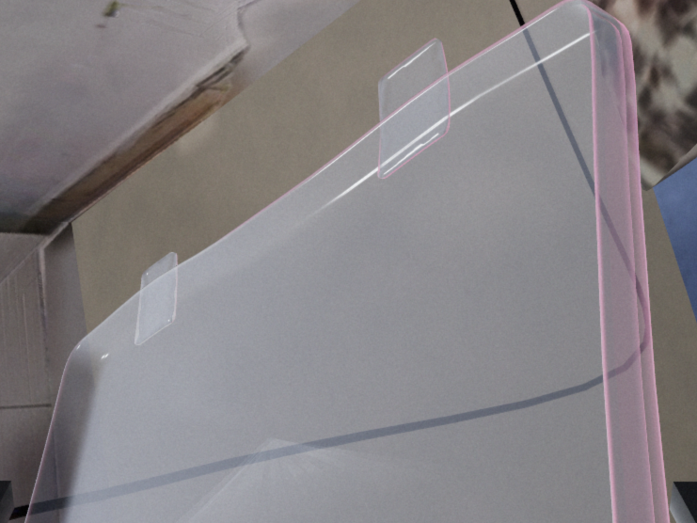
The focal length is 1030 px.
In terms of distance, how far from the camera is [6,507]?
92mm

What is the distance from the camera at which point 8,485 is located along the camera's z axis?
93mm

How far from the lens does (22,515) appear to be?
1.728 ft

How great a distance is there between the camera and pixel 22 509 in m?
0.527

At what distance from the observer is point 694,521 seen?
0.089 m

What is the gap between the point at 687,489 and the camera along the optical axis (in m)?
0.093

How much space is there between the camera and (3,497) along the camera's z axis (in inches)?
3.59
